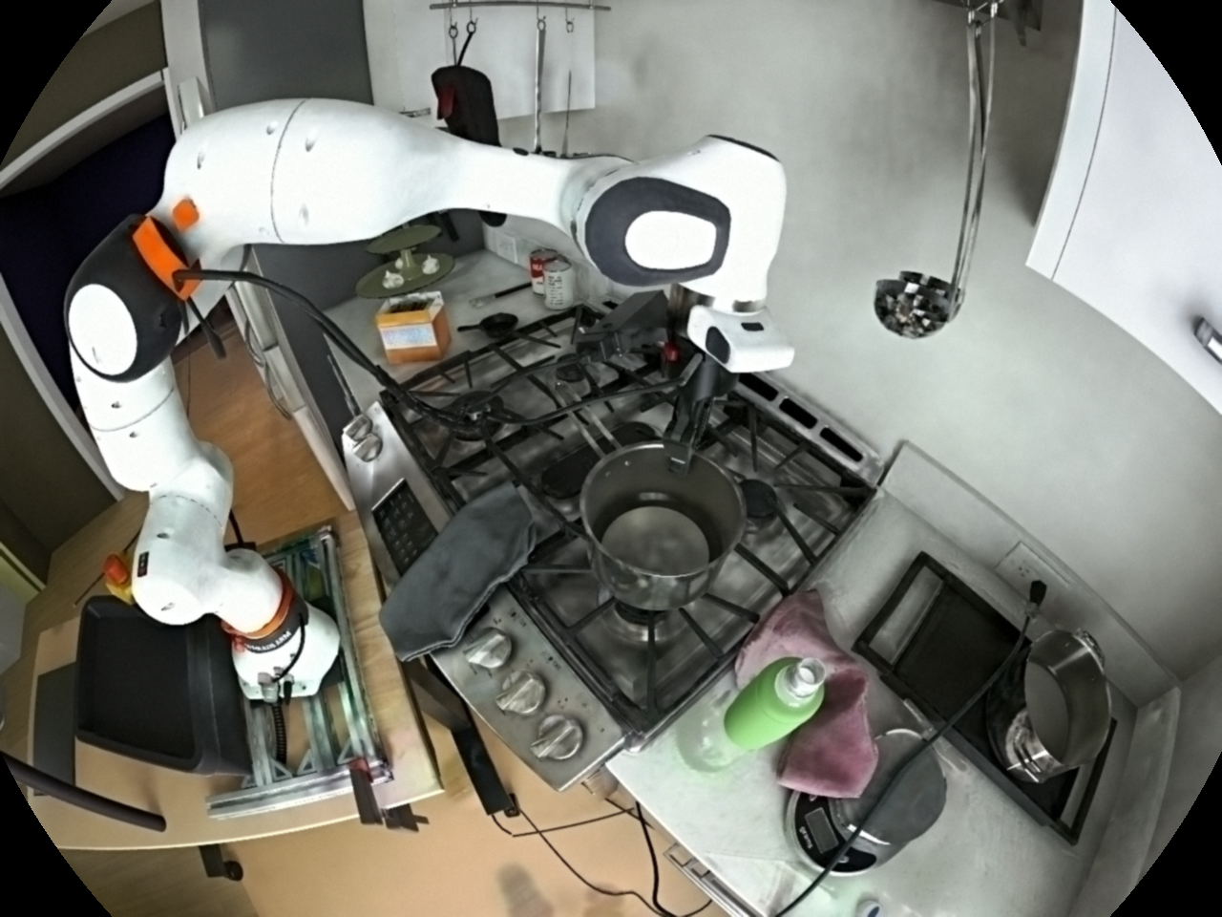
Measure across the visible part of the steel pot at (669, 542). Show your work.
Actual span ~ 17.3 cm
Opposite edges: (580, 514), (742, 491)
Span in pixels = sqrt((742 - 580)**2 + (514 - 491)**2) = 164 px
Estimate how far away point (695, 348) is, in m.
0.424
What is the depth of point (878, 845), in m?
0.327
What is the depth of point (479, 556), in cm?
59.9
